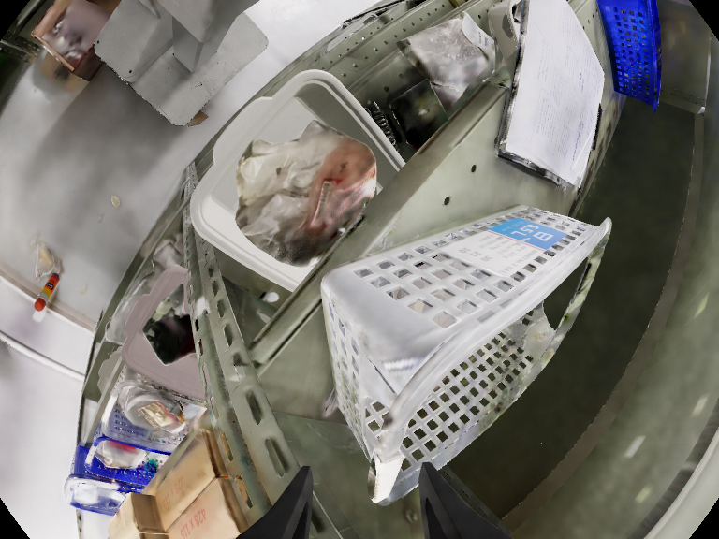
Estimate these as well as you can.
Judging by eye, the crumpled bags at (276, 182) are 349 mm from the camera.
From the lens, the white basket at (399, 340) is about 121 mm away.
The distance from the spot at pixel (200, 463) to the spot at pixel (110, 330) is 842 mm.
Seen from the camera, the spot at pixel (350, 388) lies at a depth of 186 mm.
The range from the camera to the white paper sheets at (558, 113) is 250 mm.
Measured from the camera, the blue basket at (622, 65) is 304 mm away.
